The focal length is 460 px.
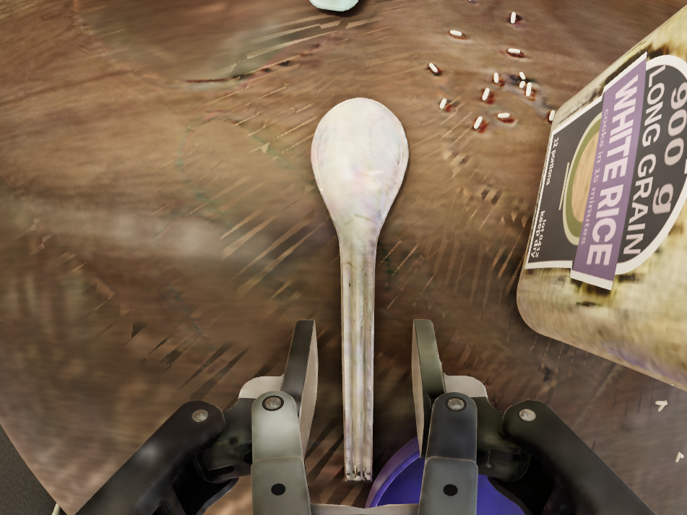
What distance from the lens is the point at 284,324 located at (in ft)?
0.583

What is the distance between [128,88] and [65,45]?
5.2 centimetres

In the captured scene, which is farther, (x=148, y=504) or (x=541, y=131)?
(x=541, y=131)

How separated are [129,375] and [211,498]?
0.090 metres

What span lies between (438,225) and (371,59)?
0.074 meters

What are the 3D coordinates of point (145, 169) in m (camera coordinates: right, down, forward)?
(-0.084, -0.038, 0.182)

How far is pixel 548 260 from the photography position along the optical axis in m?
0.139

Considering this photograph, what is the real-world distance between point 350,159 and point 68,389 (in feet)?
0.532

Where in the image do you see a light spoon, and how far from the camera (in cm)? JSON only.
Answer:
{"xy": [364, 136], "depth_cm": 16.7}

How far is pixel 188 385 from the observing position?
17.9 centimetres

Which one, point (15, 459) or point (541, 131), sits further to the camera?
point (15, 459)

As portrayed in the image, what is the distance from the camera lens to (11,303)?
7.26 inches

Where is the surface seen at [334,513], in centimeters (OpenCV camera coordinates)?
(-0.2, 5.4, 8.8)

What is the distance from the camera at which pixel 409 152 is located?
17.7 cm

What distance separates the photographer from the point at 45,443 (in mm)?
182

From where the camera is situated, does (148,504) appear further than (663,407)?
No

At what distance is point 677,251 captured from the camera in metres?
0.073

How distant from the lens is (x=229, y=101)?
0.594 feet
